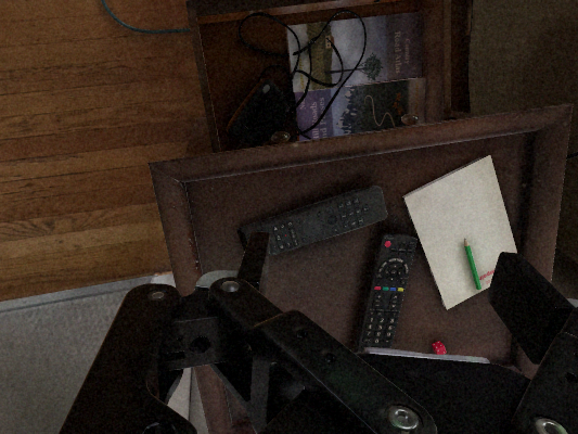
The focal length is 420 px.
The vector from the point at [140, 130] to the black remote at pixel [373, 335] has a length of 32in.
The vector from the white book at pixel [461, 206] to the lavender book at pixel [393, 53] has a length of 11in.
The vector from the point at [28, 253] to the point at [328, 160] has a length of 39in.
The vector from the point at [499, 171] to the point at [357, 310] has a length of 10in.
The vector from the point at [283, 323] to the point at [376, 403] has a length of 1in.
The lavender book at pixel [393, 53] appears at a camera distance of 27in.
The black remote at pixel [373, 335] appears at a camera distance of 22in.
